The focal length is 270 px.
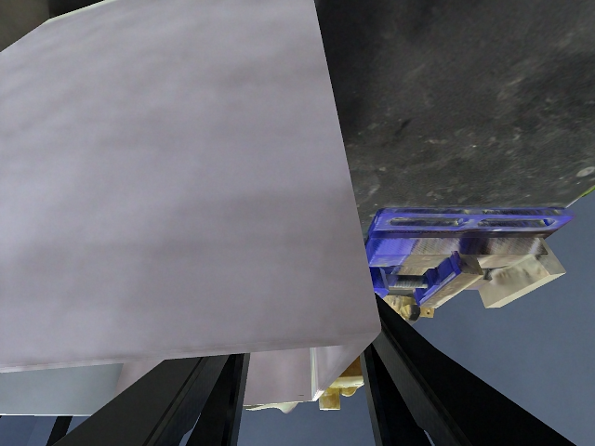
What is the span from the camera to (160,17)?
0.08m

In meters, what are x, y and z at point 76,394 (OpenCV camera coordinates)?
(-0.102, 0.079, 0.125)

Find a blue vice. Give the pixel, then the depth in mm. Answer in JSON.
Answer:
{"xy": [514, 242], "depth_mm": 269}

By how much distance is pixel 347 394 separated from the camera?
42.9 cm

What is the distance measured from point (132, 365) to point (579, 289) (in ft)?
4.70

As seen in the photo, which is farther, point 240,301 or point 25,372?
point 25,372

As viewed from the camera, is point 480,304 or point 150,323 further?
point 480,304

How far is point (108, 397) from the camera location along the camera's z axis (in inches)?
5.73

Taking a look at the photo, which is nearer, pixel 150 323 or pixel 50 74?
pixel 150 323

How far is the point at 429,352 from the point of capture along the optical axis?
0.201 ft

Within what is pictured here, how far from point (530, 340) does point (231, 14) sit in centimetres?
166.9

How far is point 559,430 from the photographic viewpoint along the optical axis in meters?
1.09

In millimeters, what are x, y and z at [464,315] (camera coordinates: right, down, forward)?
(1032, 572, 1681)

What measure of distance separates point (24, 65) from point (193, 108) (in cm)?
8.0

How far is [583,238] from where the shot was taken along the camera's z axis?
0.99 m

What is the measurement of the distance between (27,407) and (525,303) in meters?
1.64

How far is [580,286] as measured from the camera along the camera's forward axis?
3.290ft

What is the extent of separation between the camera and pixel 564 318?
1.06m
